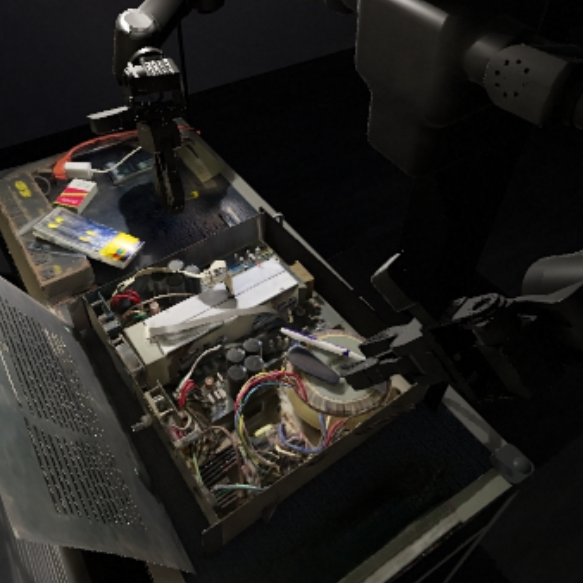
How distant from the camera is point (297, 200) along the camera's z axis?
2.44 m

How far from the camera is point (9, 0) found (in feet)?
7.32

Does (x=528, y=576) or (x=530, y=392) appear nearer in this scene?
(x=530, y=392)

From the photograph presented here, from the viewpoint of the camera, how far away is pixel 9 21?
7.490ft

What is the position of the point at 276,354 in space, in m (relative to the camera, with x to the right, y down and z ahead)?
(-0.026, 0.103, 0.929)

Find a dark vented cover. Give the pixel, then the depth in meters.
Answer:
(30, 520), 0.462 meters

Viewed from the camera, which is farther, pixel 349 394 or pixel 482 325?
pixel 349 394

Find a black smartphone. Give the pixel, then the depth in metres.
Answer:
[142,164], 1.300 metres

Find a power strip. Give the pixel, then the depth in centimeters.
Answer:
(68, 269), 102.4 centimeters

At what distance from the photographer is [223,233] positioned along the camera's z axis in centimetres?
104.2

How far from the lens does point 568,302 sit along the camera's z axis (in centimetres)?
47.8

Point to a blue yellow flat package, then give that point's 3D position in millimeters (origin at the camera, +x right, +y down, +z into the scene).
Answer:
(111, 244), at (-358, -95, 1078)

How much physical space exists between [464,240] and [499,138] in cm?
29.5

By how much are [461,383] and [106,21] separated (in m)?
2.60

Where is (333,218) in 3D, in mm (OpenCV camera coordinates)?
(177, -316, 2372)

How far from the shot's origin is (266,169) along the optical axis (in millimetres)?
2588

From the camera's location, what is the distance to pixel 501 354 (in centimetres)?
52.1

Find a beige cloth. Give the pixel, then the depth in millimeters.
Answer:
(206, 162), 1322 millimeters

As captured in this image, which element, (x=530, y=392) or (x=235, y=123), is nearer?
(x=530, y=392)

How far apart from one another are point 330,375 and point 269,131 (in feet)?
7.22

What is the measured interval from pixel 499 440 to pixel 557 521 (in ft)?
2.89

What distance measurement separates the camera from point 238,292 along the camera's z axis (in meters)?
0.94
